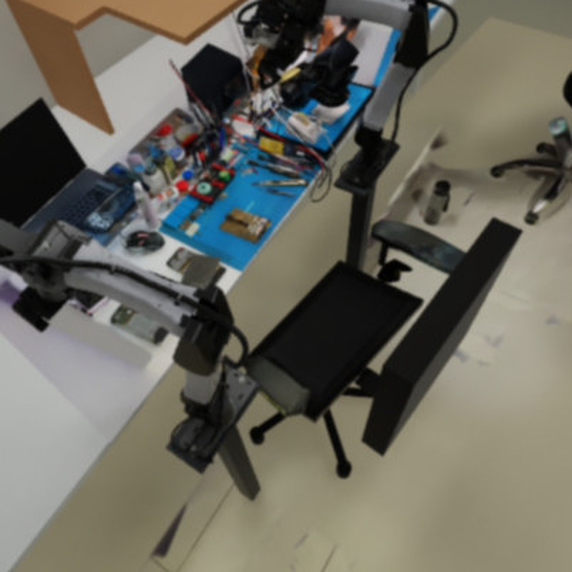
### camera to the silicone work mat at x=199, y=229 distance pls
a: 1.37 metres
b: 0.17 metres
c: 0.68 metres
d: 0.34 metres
a

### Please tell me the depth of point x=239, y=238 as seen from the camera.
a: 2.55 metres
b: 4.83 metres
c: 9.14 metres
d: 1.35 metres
d

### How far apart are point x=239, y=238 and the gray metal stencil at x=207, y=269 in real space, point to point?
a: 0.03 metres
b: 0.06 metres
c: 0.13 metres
c

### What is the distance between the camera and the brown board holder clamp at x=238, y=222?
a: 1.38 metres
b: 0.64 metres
a

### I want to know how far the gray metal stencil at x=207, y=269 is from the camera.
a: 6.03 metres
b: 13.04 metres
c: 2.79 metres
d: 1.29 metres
d

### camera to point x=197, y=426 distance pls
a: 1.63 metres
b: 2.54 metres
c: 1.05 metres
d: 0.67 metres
c

